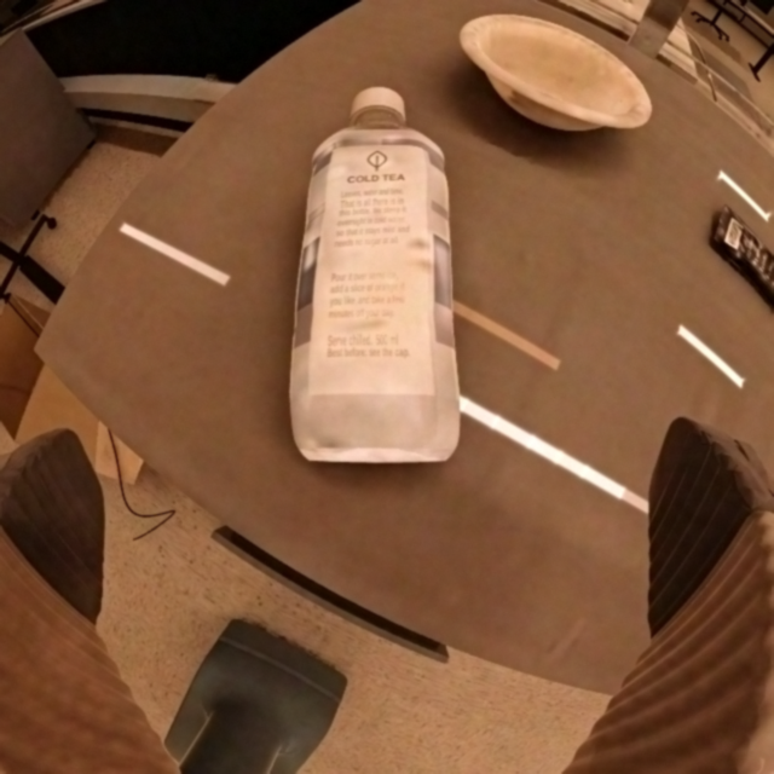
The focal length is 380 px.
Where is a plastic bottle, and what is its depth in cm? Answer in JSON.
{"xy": [374, 223], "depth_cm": 13.0}
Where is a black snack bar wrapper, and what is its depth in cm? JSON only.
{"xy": [733, 230], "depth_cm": 19.5}
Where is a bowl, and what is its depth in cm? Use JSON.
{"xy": [512, 59], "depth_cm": 21.6}
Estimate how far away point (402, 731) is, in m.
0.856
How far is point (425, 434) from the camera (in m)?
0.115
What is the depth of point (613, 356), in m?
0.185
